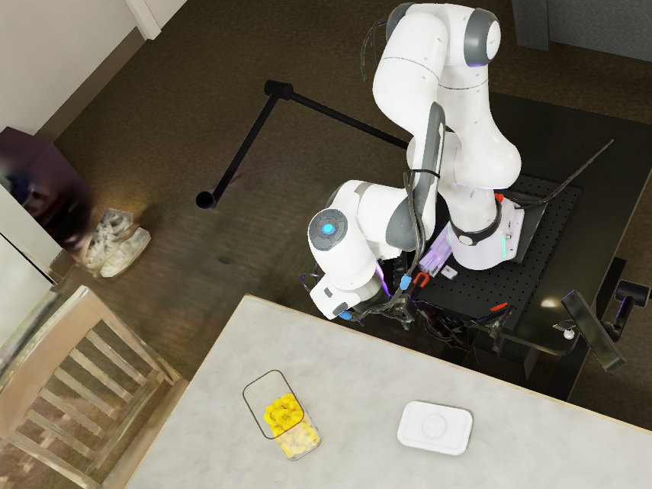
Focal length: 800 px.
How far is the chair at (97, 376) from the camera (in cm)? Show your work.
True size ≈ 41.2 cm
Edge pixels: (44, 463), (129, 327)
Size in pixels = √((129 - 44)² + (463 - 327)²) = 160 px
Distance = focal length × true size / size in pixels = 800 × 41.2 / 160 = 206.0 cm
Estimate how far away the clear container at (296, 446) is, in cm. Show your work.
True size ≈ 21.0 cm
Edge pixels: (257, 378), (304, 455)
Size in pixels = √((304 - 257)² + (455 - 378)²) = 90 px
Distance = focal length × true size / size in pixels = 800 × 21.0 / 90 = 186.7 cm
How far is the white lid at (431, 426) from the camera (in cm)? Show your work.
True size ≈ 16.0 cm
Edge pixels: (401, 421), (469, 434)
Size in pixels = √((469 - 401)² + (434 - 421)²) = 69 px
Distance = focal length × true size / size in pixels = 800 × 16.0 / 69 = 185.5 cm
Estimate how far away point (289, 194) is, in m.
3.352
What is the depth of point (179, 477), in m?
1.904
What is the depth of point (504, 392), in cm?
184.6
